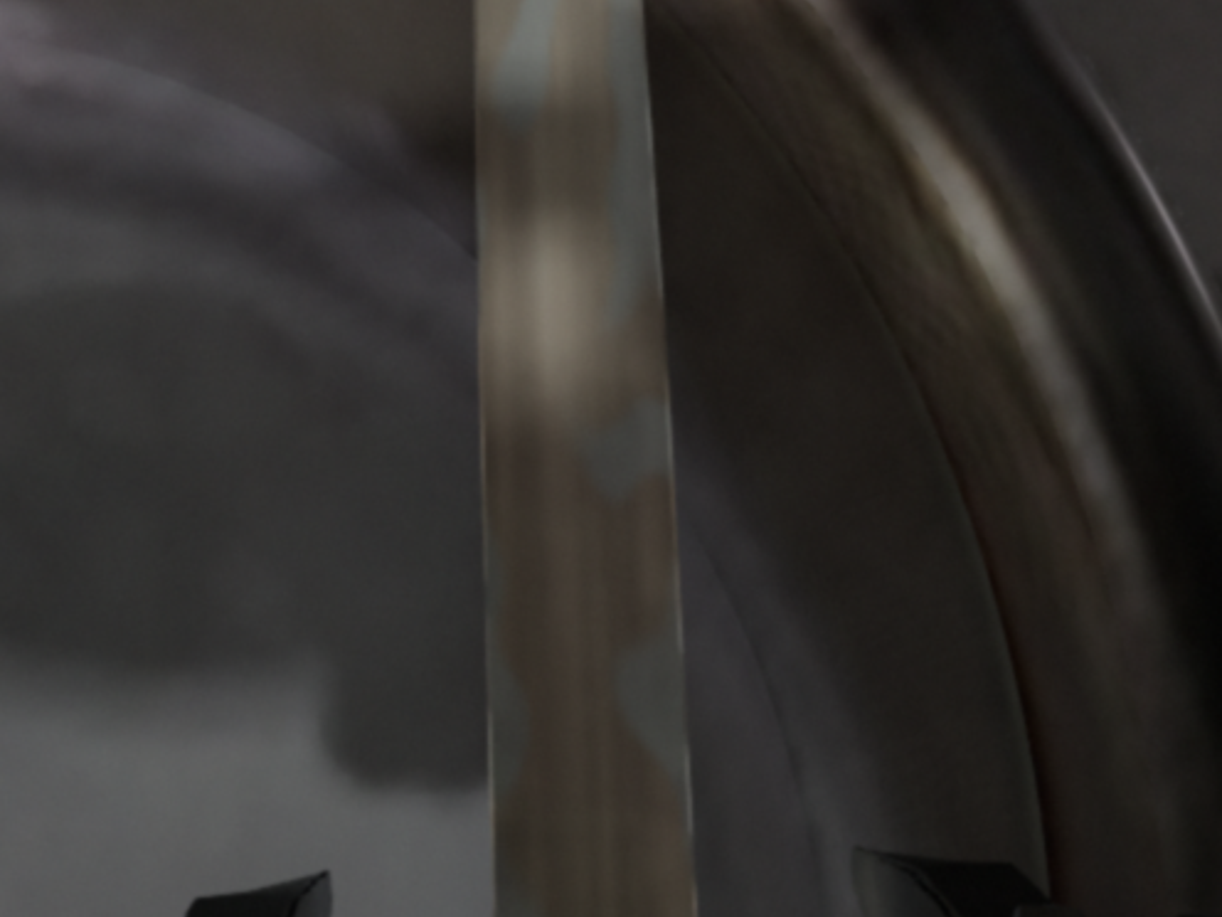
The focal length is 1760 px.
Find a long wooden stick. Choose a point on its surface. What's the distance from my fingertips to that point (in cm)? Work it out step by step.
Where the fingertips would meet: pixel (592, 875), depth: about 23.3 cm
Long wooden stick: pixel (587, 122), depth: about 24.8 cm
Forward = object depth - fingertip depth = 24.8 - 23.3 = 1.5 cm
Right of the fingertips: about 0.0 cm
Down from the fingertips: about -10.3 cm
Straight-line distance = sqrt(forward^2 + right^2 + down^2) = sqrt(1.5^2 + 0.0^2 + (-10.3)^2) = 10.4 cm
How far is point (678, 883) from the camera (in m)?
0.221
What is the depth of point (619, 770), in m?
0.224
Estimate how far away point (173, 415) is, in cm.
35.3
